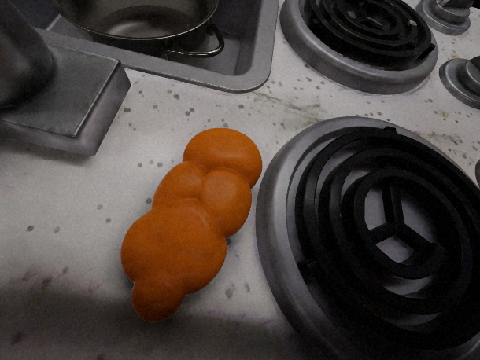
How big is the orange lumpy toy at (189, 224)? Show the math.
Actual size: about 7.5 cm
Edges: (133, 308), (249, 138)
Size in the image = sqrt((249 - 133)^2 + (308 - 138)^2) = 206 px
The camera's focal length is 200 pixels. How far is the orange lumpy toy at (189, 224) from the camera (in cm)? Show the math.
Depth = focal length * actual size / size in the image = 200 * 7.5 / 206 = 7.3 cm
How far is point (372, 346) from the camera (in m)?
0.08
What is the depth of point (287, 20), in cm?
15.6
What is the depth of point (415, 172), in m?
0.11
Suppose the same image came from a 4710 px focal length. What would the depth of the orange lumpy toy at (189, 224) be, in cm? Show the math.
Depth = focal length * actual size / size in the image = 4710 * 7.5 / 206 = 171.5 cm
